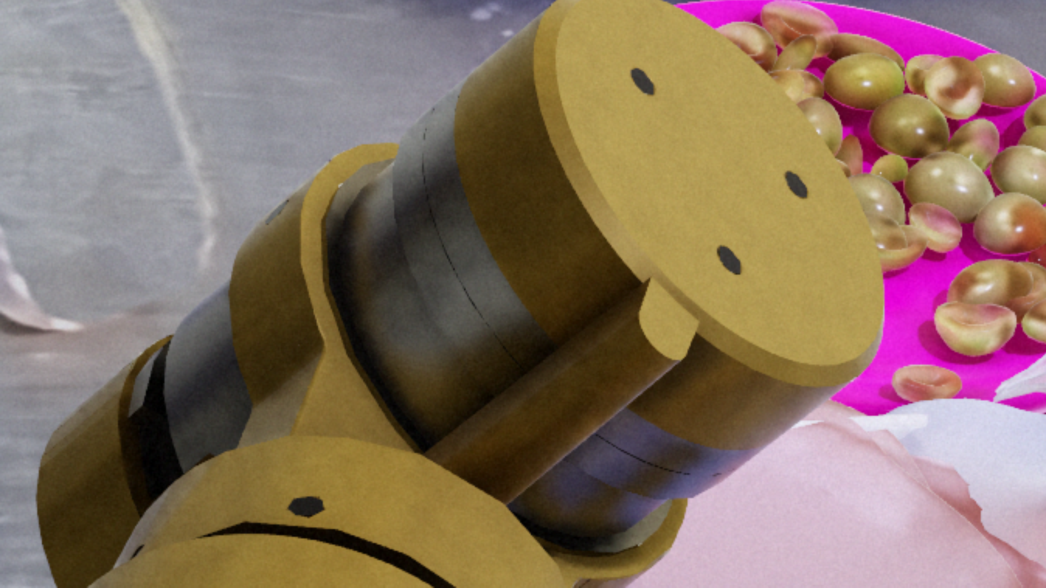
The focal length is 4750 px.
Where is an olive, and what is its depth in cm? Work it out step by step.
Pixel: (921, 129)
Edge pixels: (872, 113), (948, 139)
Size in the image = √((948 - 872)² + (139 - 113)²) = 80 px
Real size ≈ 2.1 cm
Distance = focal length · real size / size in the image = 4750 · 2.1 / 80 = 124.7 cm
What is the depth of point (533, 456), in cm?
58.8
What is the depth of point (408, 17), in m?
1.246
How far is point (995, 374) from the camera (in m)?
1.152
